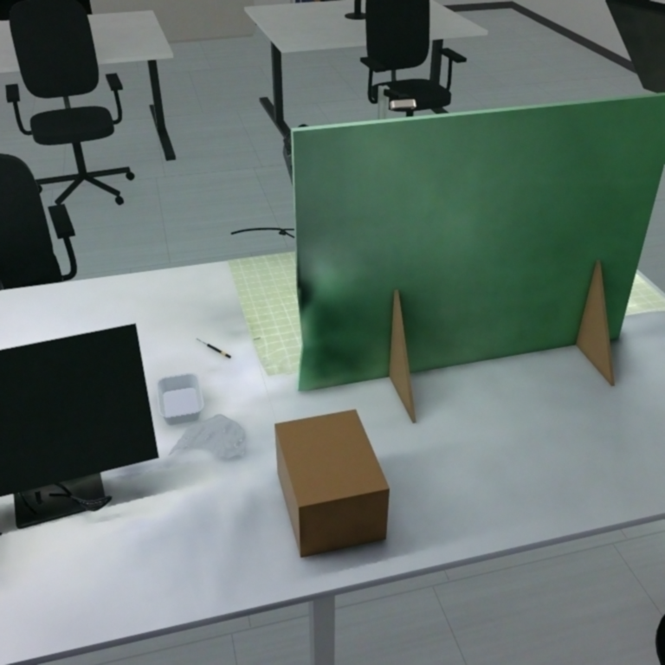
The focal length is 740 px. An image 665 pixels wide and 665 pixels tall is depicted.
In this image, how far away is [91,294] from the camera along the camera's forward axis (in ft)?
8.12

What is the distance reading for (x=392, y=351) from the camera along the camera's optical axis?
205.5 centimetres

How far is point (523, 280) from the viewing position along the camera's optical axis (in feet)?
6.71

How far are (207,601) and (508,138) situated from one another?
1.26m

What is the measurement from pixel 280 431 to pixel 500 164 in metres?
0.84

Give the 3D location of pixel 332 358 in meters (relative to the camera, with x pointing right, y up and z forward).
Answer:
(0.001, -0.073, 2.034)

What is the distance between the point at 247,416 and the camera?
2.00m

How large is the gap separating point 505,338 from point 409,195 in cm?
60.1

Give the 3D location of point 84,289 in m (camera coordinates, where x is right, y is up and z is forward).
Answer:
(-0.843, 0.146, 2.501)

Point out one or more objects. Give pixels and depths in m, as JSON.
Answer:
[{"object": "carton", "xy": [346, 480], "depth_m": 1.586}, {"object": "screen board", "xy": [511, 276], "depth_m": 2.027}, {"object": "light gray food box", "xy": [175, 398], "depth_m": 2.049}, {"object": "light gray wrapping", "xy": [227, 433], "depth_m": 1.925}]

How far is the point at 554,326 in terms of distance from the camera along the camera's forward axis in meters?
2.18

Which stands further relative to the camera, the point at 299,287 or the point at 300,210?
the point at 299,287

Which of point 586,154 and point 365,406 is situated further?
point 365,406

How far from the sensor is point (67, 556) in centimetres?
163.2

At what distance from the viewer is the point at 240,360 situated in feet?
7.19

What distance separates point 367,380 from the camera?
2.12 meters

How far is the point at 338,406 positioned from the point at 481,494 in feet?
1.53
